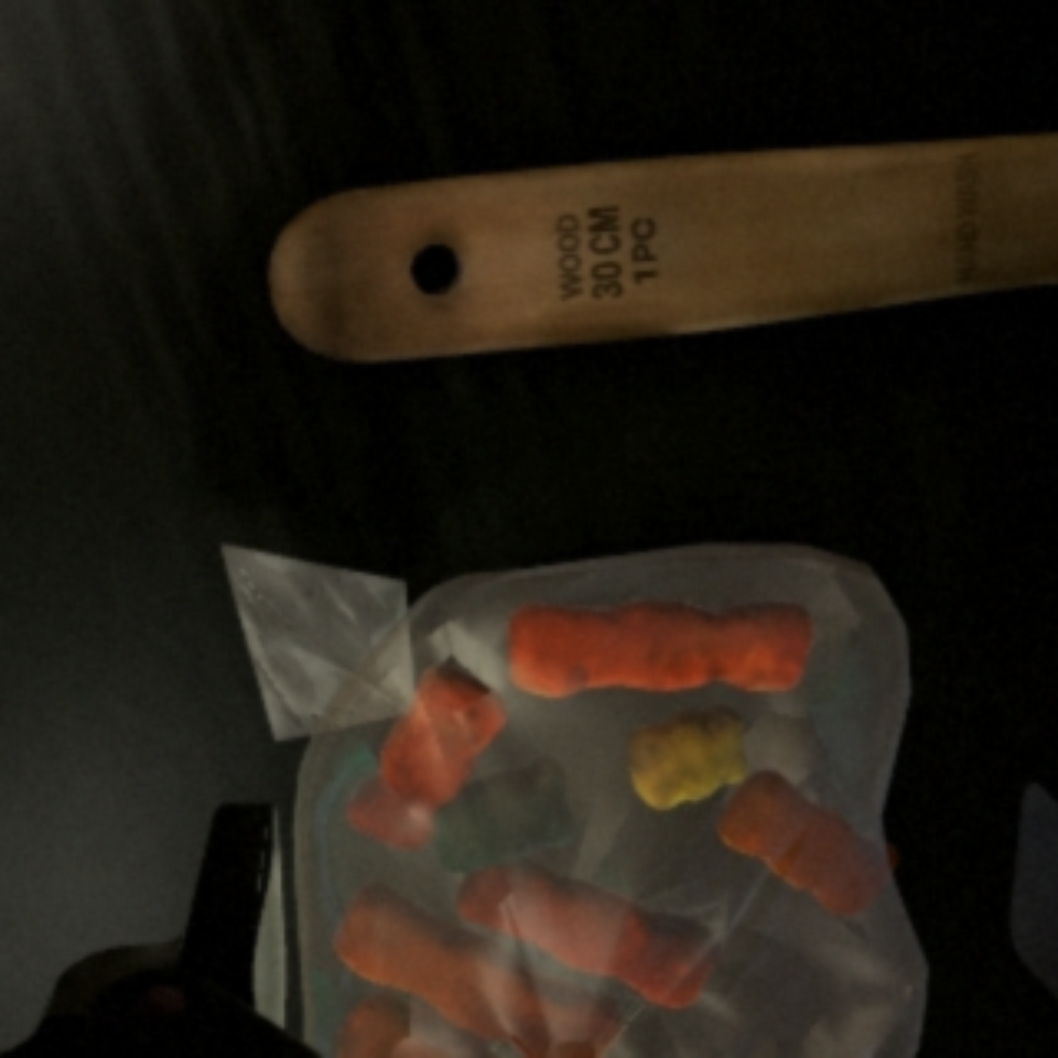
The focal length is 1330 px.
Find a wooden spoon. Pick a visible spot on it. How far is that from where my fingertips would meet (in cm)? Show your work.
Where the fingertips would meet: pixel (624, 823), depth ≈ 16.7 cm
Wooden spoon: pixel (1029, 216), depth ≈ 17.0 cm
Ahead = object depth − fingertip depth = 17.0 − 16.7 = 0.3 cm
Right of the fingertips ≈ 5.2 cm
Down from the fingertips ≈ -7.7 cm
Total distance = √(ahead² + right² + down²) = √(0.3² + 5.2² + (-7.7)²) = 9.3 cm
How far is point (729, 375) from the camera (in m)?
0.182
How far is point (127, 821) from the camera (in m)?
0.195
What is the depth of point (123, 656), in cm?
19.0
